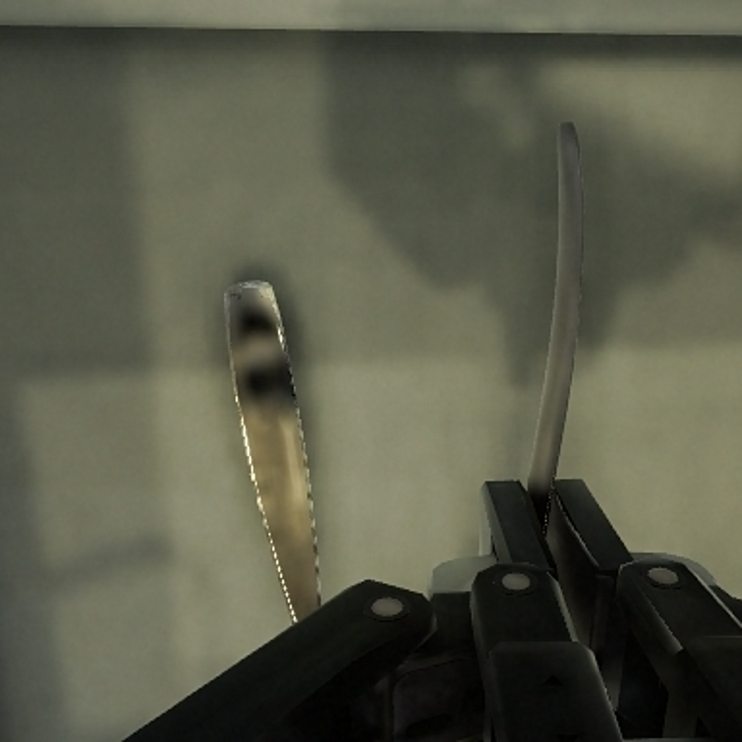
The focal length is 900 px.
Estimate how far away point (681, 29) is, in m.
0.179
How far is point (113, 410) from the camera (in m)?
0.190
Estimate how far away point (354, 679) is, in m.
0.108
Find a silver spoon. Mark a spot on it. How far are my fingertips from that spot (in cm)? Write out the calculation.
Where the fingertips would meet: at (529, 525), depth ≈ 17.0 cm
Silver spoon: at (259, 383), depth ≈ 18.6 cm
Forward = object depth − fingertip depth = 18.6 − 17.0 = 1.6 cm
Right of the fingertips ≈ -5.4 cm
Down from the fingertips ≈ -2.8 cm
Total distance = √(forward² + right² + down²) = √(1.6² + (-5.4)² + (-2.8)²) = 6.3 cm
